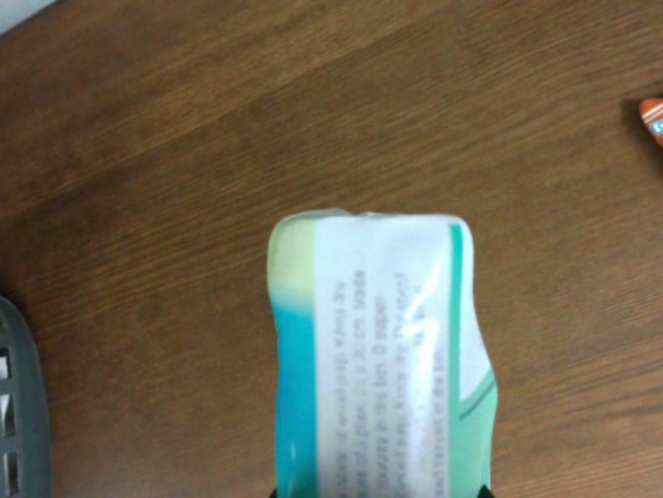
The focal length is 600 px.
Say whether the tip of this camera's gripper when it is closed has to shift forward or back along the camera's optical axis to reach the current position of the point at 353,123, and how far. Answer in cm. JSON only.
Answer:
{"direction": "forward", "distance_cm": 28.9}

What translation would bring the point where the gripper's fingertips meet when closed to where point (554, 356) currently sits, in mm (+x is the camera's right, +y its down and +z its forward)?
(119, 23, 243)

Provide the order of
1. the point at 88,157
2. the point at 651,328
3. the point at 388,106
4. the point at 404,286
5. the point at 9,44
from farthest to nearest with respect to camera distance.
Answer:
the point at 9,44, the point at 88,157, the point at 388,106, the point at 651,328, the point at 404,286

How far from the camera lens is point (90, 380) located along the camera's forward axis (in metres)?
0.428

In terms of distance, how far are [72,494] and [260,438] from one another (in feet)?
0.505

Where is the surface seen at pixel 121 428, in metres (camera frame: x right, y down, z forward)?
(-0.148, 0.126, 0.418)

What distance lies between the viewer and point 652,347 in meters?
0.326

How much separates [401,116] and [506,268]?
0.114 m

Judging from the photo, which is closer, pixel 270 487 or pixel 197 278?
pixel 270 487

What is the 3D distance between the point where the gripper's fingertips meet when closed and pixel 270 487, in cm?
31.2

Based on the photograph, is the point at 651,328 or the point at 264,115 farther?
the point at 264,115

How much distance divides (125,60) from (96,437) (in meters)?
0.275

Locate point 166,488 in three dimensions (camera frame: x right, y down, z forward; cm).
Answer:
(-11.2, 16.3, 40.4)

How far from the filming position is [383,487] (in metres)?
0.070

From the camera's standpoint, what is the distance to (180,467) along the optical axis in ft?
1.318

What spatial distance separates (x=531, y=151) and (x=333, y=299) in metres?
0.311

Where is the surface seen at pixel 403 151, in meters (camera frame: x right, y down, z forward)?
(0.045, -0.061, 0.374)

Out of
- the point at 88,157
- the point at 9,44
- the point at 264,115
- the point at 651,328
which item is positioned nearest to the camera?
the point at 651,328

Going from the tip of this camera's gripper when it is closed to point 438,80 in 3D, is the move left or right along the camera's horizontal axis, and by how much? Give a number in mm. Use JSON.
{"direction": "right", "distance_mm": 59}

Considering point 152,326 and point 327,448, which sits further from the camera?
point 152,326

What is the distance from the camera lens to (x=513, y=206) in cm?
35.2

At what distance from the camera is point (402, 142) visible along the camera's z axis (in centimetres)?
37.5

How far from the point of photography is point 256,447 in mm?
387

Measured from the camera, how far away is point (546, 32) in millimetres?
354

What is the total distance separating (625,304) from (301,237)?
0.310 m

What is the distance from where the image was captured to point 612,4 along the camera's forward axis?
345 millimetres
